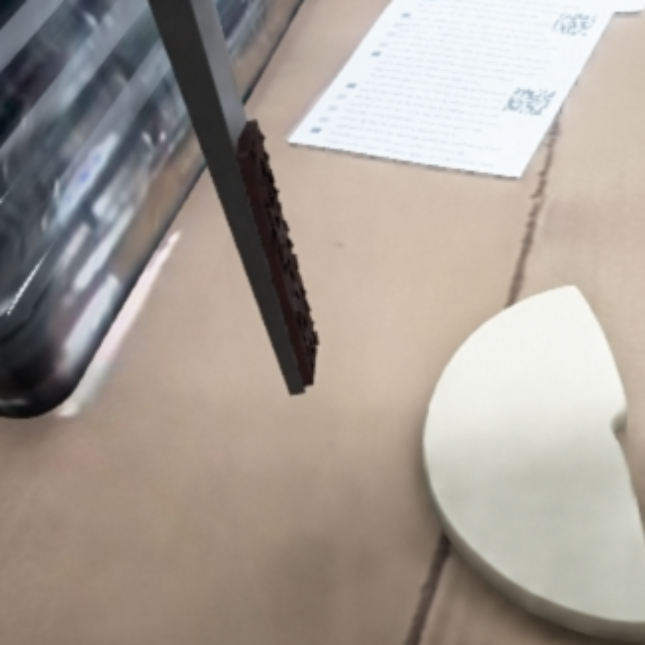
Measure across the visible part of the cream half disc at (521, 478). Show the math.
Actual size ≈ 4.9 cm
Endpoints: (428, 494), (626, 460)
Apparent size = √((626 - 428)² + (494 - 460)²) = 201 px
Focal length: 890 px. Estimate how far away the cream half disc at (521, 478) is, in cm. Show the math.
Distance = focal length · actual size / apparent size = 890 · 4.9 / 201 = 21.7 cm
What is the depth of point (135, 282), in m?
0.298
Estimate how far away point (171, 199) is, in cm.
31.5
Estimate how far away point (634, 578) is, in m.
0.197
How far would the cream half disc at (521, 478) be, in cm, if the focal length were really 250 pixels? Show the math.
Distance = focal length · actual size / apparent size = 250 · 4.9 / 201 = 6.1 cm
